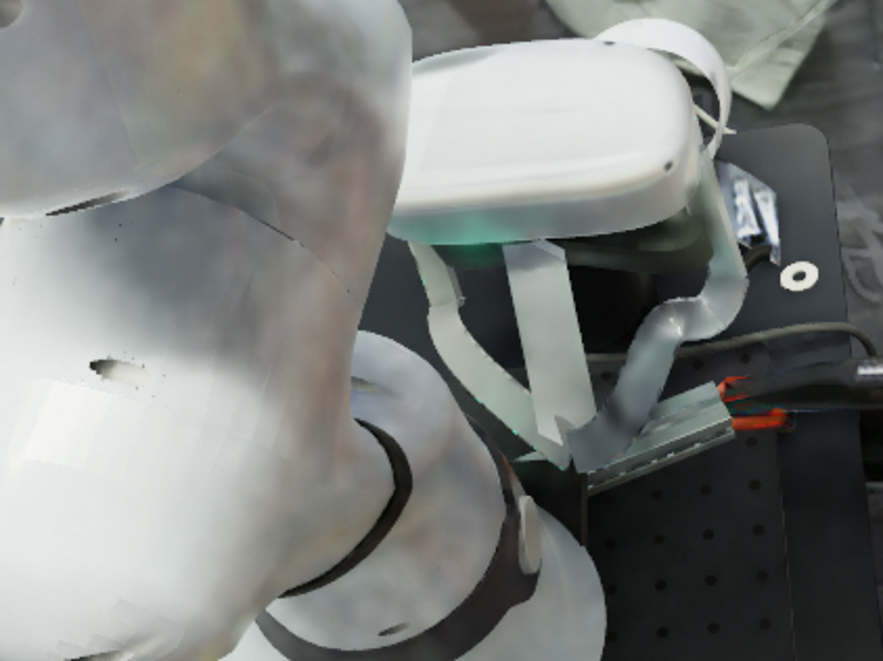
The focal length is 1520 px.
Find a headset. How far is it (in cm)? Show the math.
Location: (557, 168)
Edge pixels: (502, 44), (627, 447)
Size in the image = √((627 − 502)² + (447 − 44)²) = 422 px
Actual size ≈ 19.7 cm
Distance from the camera = focal length × actual size ÷ size in the image = 1520 × 19.7 ÷ 422 = 71.0 cm
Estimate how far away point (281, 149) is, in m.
0.42
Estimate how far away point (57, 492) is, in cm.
38.8
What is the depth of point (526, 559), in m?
0.64
